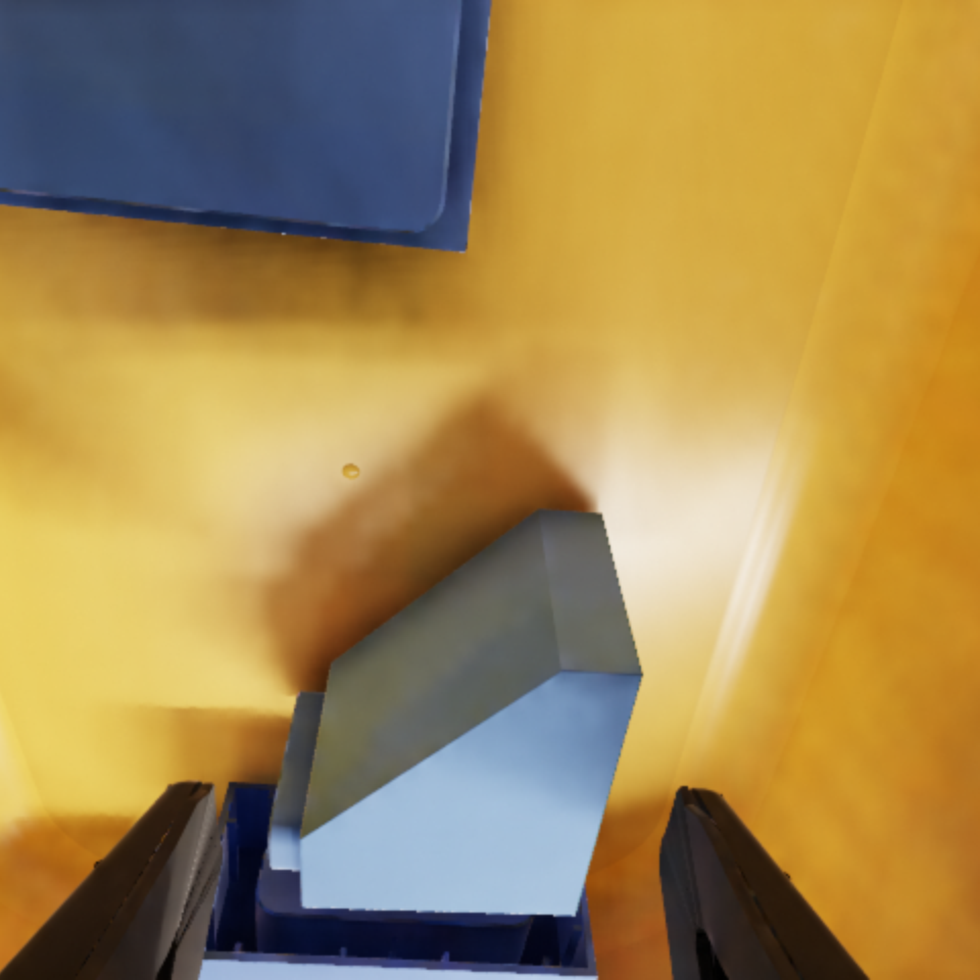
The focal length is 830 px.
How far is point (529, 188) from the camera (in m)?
0.10
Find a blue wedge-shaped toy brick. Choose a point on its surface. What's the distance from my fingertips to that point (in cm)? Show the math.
Where the fingertips would meet: at (447, 826), depth ≈ 10.1 cm
Blue wedge-shaped toy brick: at (462, 691), depth ≈ 10.3 cm
Forward = object depth - fingertip depth = 10.3 - 10.1 = 0.2 cm
Right of the fingertips ≈ 0.2 cm
Down from the fingertips ≈ -1.6 cm
Total distance = sqrt(forward^2 + right^2 + down^2) = sqrt(0.2^2 + 0.2^2 + (-1.6)^2) = 1.6 cm
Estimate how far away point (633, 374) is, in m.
0.11
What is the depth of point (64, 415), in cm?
11.0
